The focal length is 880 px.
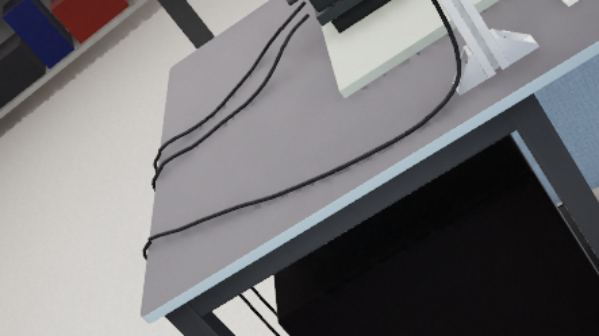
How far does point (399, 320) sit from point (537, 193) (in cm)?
19.5

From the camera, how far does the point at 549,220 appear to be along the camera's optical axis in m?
0.868

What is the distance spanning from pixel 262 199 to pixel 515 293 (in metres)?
0.312

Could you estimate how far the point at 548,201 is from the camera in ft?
2.811

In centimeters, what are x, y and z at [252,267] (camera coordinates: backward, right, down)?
(-74.4, -4.0, 8.4)

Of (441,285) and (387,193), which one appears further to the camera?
(441,285)

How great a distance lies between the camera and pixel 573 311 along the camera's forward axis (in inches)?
36.57

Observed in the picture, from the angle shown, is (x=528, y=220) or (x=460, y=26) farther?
(x=528, y=220)

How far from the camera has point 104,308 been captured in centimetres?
232.0

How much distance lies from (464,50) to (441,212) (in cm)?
22.3

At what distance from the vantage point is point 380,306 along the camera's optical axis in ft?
2.971

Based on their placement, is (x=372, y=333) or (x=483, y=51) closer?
(x=483, y=51)

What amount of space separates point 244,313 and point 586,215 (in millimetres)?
1264

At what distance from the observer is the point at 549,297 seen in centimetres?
91.7

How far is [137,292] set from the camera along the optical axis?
7.482 ft

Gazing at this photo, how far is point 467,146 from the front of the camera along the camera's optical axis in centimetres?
70.1

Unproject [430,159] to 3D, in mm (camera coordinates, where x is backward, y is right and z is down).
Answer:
(-705, 105, -6)

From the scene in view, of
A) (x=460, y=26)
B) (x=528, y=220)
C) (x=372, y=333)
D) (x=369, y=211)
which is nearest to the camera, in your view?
(x=460, y=26)

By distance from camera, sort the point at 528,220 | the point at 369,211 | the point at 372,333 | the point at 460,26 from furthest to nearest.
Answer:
the point at 372,333 → the point at 528,220 → the point at 369,211 → the point at 460,26

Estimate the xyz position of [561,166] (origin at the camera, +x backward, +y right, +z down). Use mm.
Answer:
(-715, 212, -1)

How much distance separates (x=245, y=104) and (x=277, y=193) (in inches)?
8.33

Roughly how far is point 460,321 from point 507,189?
0.163 metres

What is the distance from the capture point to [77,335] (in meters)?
2.298
